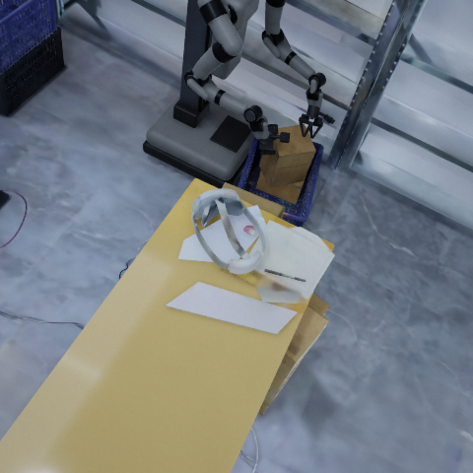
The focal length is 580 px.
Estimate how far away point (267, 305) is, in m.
1.837
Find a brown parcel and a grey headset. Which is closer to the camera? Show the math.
Brown parcel: at (292, 193), depth ≈ 293.3 cm
Grey headset: at (231, 201), depth ≈ 192.9 cm
Comparison: 192.9 < 293.3
Closer: grey headset
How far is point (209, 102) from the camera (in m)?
2.896
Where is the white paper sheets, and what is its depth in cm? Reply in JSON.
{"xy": [292, 251], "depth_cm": 197.0}
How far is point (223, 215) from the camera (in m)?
1.859
